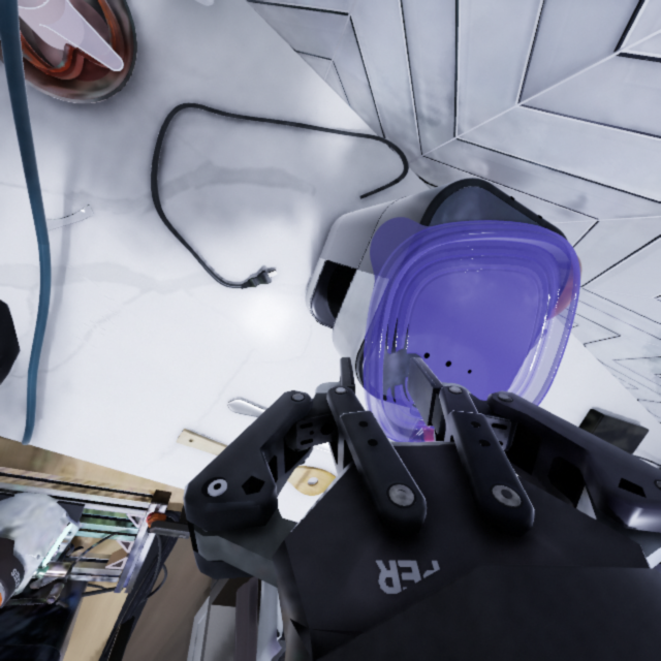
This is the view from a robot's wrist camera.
- how far ahead along the gripper direction is the loose black cord located at column 261, row 278
(Unit: metres) Tell me briefly.
- Roughly 0.237 metres.
- I need the approach-axis distance from the fingertips to the dark teal cable located at column 12, row 55. (Unit: metres) Tell me briefly.
- Something like 0.066 metres.
- Is the dark teal cable located at column 12, row 55 leftwards compared to the claw? Return a boolean.
- true
- Would the spot at pixel column 162, row 114 remain out ahead of the end effector after it moves 0.4 metres forward? Return a boolean.
- false
